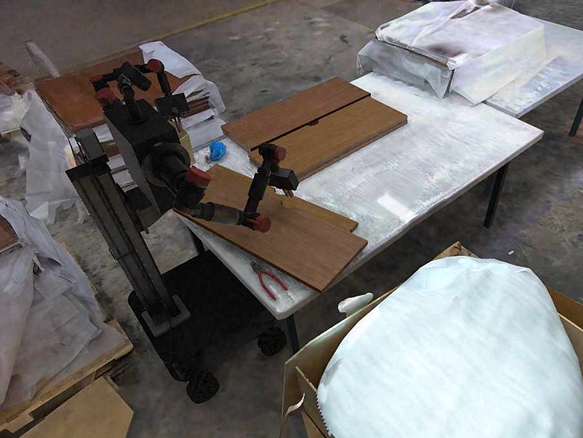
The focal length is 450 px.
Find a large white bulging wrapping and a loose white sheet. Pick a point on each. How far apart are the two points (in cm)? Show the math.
Large white bulging wrapping: at (459, 332), depth ≈ 117.4 cm
Loose white sheet: at (171, 64), depth ≈ 330.2 cm
Gap across the image ≈ 218.7 cm
Depth gap = 330.2 - 117.4 = 212.8 cm
Straight-line distance = √(gap across the image² + depth gap²) = √(218.7² + 212.8²) = 305.1 cm
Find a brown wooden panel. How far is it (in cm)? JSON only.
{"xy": [355, 131], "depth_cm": 241.5}
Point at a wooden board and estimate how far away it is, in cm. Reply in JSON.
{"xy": [318, 169], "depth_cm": 224.6}
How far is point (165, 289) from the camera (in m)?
2.00
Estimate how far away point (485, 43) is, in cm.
274.5
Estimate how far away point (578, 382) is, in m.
1.10
